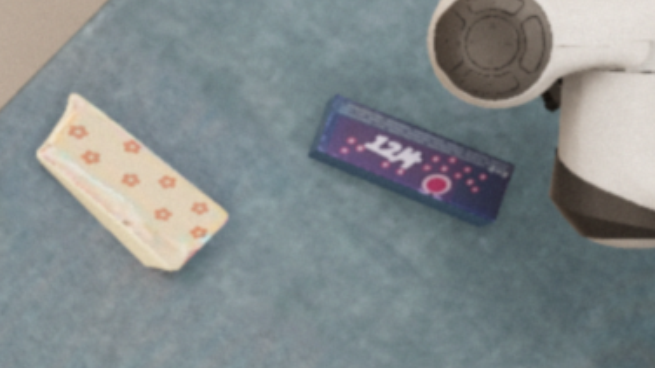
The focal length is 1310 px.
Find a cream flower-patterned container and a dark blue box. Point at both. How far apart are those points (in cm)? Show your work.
Cream flower-patterned container: at (107, 164), depth ~ 106.5 cm
Dark blue box: at (425, 157), depth ~ 108.7 cm
Difference across the image ~ 26.4 cm
Depth difference = 108.7 - 106.5 = 2.2 cm
Distance = sqrt(difference across the image**2 + depth difference**2) = sqrt(26.4**2 + 2.2**2) = 26.5 cm
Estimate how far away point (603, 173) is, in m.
0.796
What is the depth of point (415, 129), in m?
1.090
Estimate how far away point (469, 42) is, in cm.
77.9
